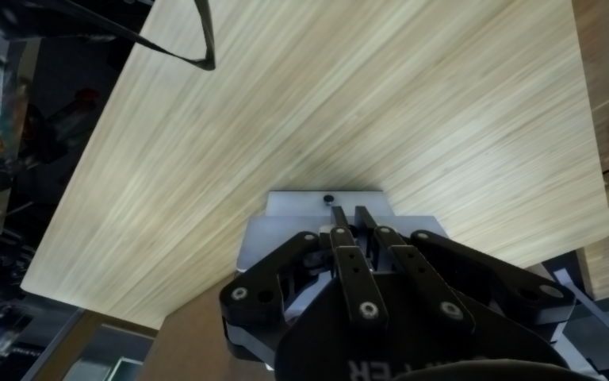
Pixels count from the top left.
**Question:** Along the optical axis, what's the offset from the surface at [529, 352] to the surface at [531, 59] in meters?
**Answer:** 0.155m

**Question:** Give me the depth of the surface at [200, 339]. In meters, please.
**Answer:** 0.356m

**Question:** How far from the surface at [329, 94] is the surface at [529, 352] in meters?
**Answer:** 0.230m

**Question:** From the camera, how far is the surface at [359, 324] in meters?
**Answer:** 0.063m

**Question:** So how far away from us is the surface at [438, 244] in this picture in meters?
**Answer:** 0.109m

